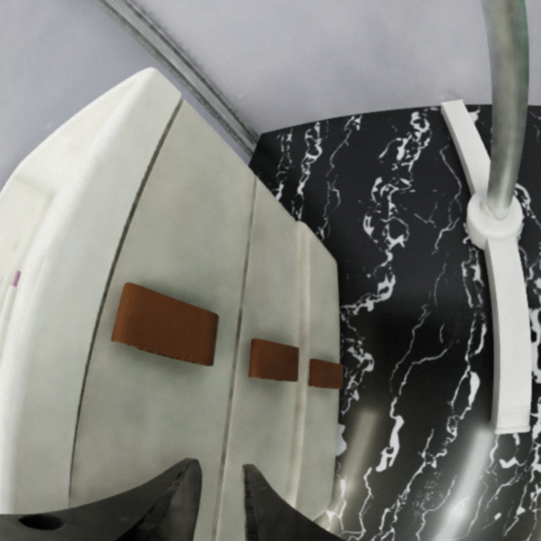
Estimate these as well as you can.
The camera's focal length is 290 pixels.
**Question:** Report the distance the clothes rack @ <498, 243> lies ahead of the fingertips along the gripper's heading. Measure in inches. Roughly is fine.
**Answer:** 5 in.

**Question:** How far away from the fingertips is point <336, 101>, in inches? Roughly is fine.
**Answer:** 17 in.

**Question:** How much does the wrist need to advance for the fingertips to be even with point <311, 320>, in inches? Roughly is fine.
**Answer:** 5 in.

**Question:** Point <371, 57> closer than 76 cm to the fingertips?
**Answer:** Yes.

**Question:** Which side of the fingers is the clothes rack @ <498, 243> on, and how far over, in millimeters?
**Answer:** 228 mm right.

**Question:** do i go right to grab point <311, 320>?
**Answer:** Yes.

